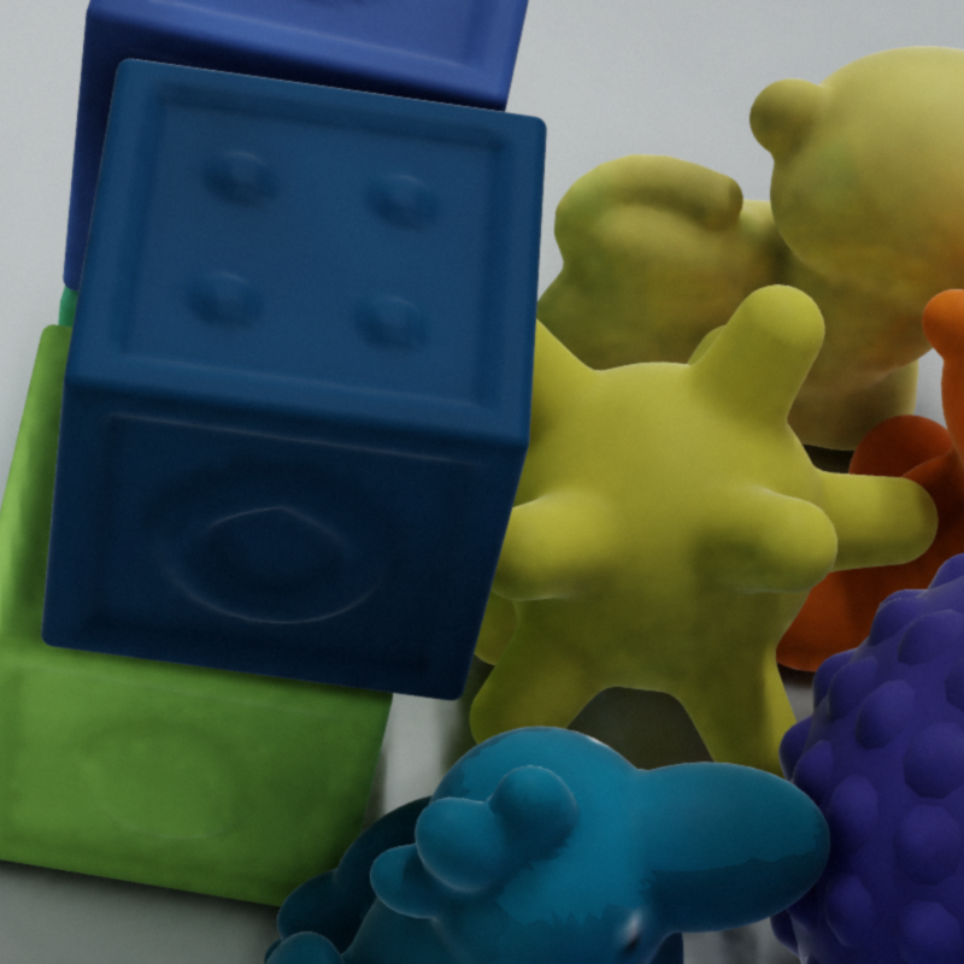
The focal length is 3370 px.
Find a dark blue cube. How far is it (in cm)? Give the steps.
Location: (216, 357)
Opposite edges: (259, 674), (342, 89)
Size in pixels = sqrt((342 - 259)**2 + (674 - 89)**2) = 591 px
Physical size ~ 7.4 cm
Depth = focal length * physical size / size in pixels = 3370 * 7.4 / 591 = 42.2 cm
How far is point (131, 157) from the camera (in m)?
0.410
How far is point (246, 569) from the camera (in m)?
0.414
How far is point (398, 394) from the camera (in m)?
0.392
